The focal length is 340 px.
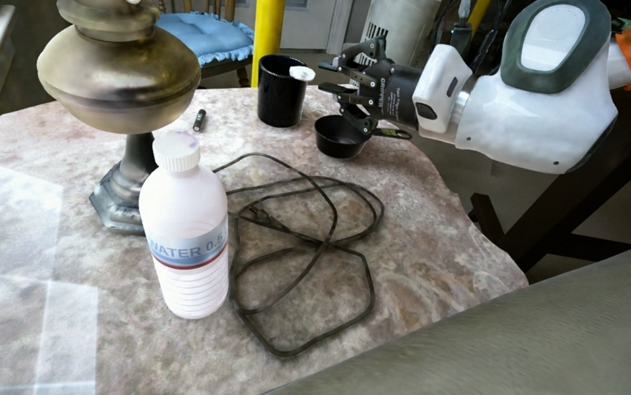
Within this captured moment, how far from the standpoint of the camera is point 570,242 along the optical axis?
959mm

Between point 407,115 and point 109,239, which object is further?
point 407,115

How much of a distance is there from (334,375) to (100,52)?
30.4cm

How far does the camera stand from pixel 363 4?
2.097 metres

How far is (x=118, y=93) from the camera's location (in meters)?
0.275

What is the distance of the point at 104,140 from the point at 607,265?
644 mm

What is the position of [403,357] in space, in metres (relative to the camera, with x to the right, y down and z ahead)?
(0.060, 0.110, 0.235)

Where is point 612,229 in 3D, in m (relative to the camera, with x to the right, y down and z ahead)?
(1.262, 0.138, 1.454)

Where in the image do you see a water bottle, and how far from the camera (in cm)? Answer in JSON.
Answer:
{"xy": [183, 245], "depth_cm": 25.1}

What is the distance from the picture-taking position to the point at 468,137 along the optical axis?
39.4 cm

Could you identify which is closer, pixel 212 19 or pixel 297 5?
pixel 212 19

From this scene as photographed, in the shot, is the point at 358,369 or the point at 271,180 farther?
the point at 271,180

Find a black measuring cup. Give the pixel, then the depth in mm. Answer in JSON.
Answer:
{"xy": [350, 139], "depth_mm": 601}

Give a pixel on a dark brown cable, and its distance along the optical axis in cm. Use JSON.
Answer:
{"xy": [262, 212], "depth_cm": 43.8}

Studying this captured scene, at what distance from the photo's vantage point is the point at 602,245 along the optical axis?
3.191 feet

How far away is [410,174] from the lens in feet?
1.864

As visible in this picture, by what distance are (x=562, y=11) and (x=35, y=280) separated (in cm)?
58.4

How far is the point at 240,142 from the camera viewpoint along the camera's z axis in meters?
0.551

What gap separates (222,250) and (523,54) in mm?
349

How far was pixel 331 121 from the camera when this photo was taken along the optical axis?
58.5 cm

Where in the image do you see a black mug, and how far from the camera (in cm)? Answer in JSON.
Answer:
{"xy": [280, 92], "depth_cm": 54.3}
